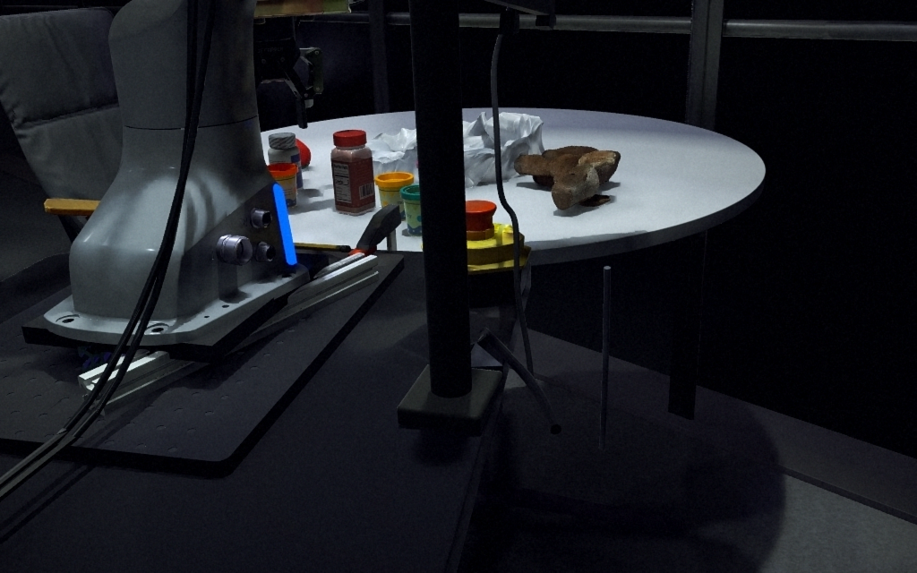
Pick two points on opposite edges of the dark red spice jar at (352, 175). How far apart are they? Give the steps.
Actual span ≈ 9.0 cm
Edges: (350, 146), (355, 214)
Apparent span = sqrt((355 - 350)^2 + (214 - 146)^2) = 68 px
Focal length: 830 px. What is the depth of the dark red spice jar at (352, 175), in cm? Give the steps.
Distance = focal length * actual span / apparent span = 830 * 9.0 / 68 = 109.9 cm
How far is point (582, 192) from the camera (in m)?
1.075
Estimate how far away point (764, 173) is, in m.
1.243
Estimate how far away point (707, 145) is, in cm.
143.3
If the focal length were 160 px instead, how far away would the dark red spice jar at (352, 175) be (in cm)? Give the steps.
Distance = focal length * actual span / apparent span = 160 * 9.0 / 68 = 21.2 cm
